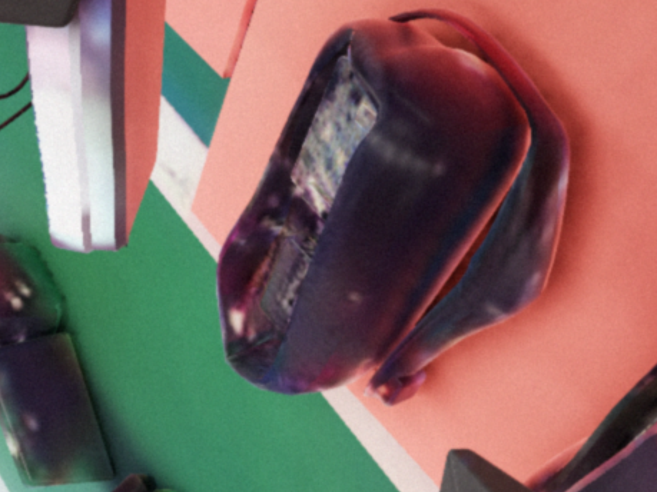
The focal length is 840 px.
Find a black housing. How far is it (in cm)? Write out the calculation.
Location: (342, 298)
Edge pixels: (322, 391), (495, 40)
Span in the image = √((495 − 322)² + (391 − 40)²) = 391 px
Real span ≈ 10.1 cm
Depth = focal length × real span / span in the image = 840 × 10.1 / 391 = 21.7 cm
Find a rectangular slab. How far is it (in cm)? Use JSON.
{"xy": [112, 145], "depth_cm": 15.7}
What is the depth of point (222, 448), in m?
0.389
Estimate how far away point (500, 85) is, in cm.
19.3
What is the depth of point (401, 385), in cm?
23.9
